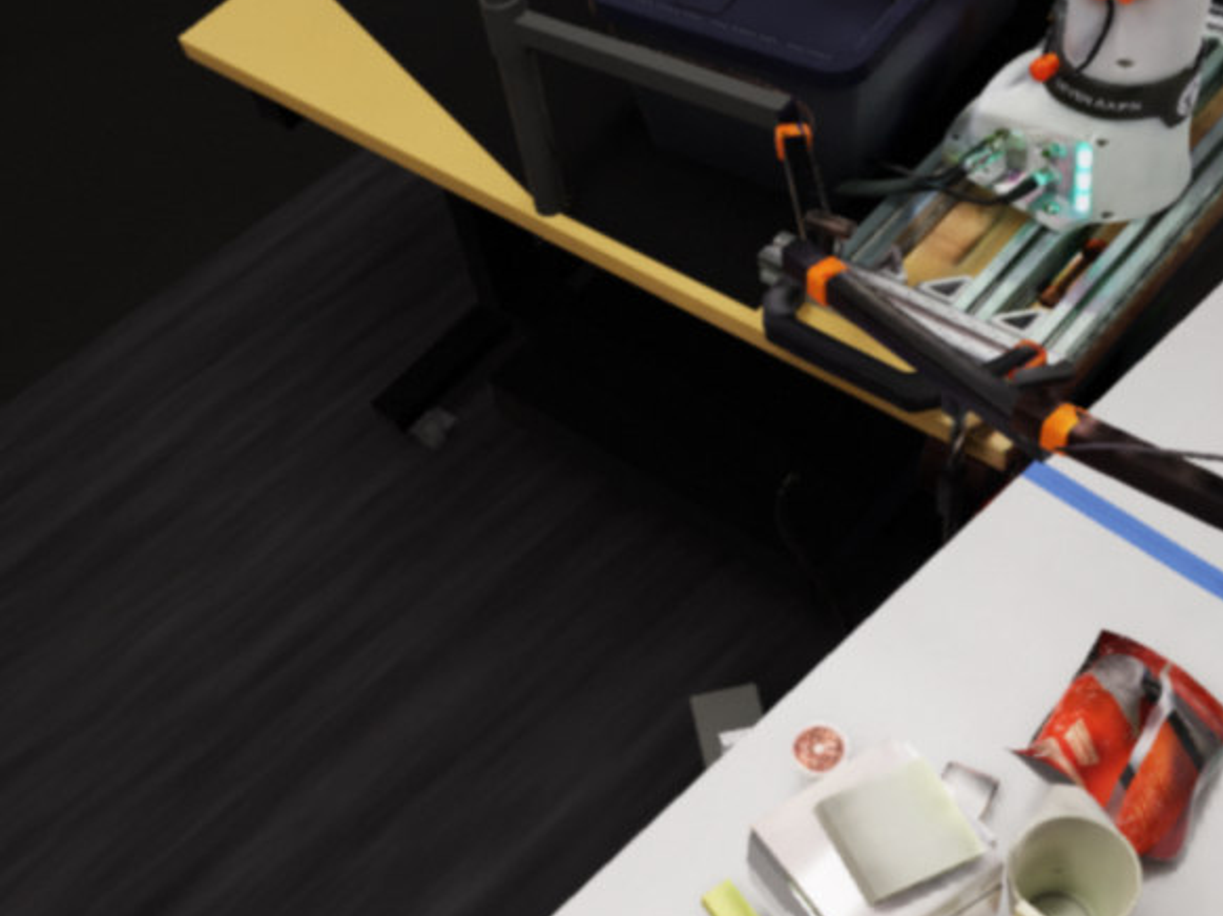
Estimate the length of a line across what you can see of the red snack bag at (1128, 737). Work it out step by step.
Real size ≈ 11.3 cm
Endpoints: (1067, 688), (1197, 792)
Size in the image = √((1197 - 1067)² + (792 - 688)²) = 166 px
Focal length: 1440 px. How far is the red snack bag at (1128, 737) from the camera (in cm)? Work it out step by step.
Depth = focal length × real size / size in the image = 1440 × 11.3 / 166 = 98.0 cm
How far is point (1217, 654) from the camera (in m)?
1.106
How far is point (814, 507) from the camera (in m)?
1.920
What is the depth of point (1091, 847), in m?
0.970
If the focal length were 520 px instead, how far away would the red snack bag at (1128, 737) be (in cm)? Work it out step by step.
Depth = focal length × real size / size in the image = 520 × 11.3 / 166 = 35.4 cm
